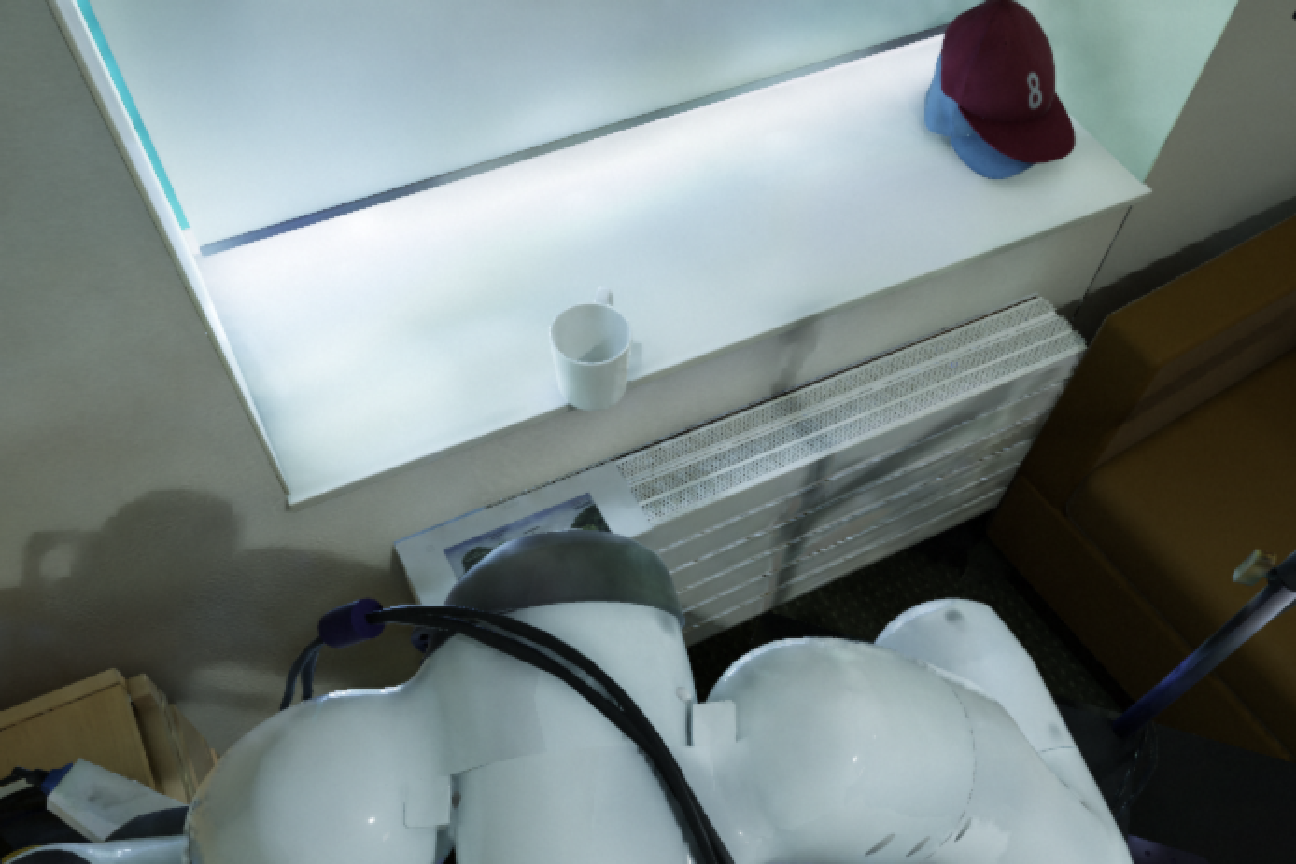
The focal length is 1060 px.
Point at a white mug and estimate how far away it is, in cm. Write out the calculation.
Pixel: (587, 329)
Endpoints: (584, 302), (605, 408)
Size in the image = sqrt((605 - 584)^2 + (408 - 302)^2) = 108 px
Physical size ≈ 12.2 cm
Distance = focal length * physical size / size in the image = 1060 * 12.2 / 108 = 119.7 cm
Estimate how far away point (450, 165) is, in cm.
136.1
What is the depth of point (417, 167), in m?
1.338
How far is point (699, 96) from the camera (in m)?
1.483
